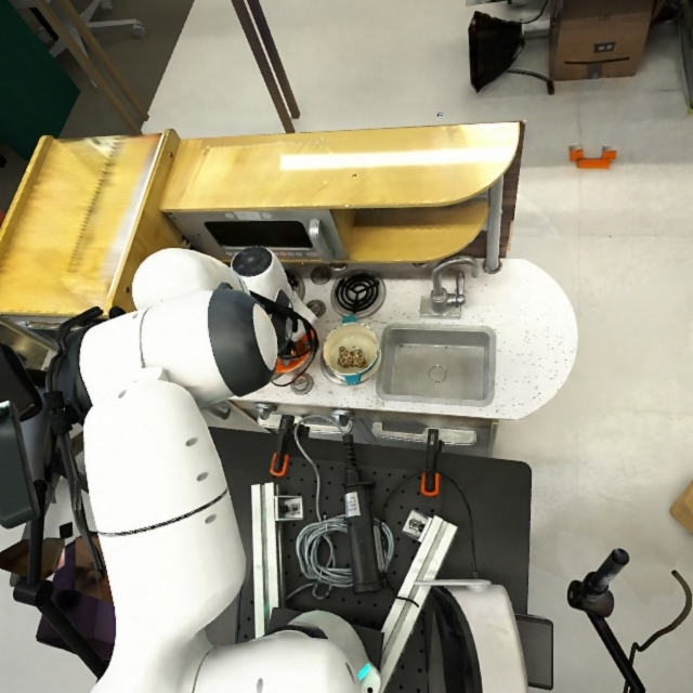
distance from the tap spout at x=436, y=289 to the sink at x=408, y=364 (m):
0.2
closest between the sink at x=408, y=364 and the surface at x=89, y=444:
surface at x=89, y=444
the black cylinder at x=369, y=565 depth value (m):
0.8
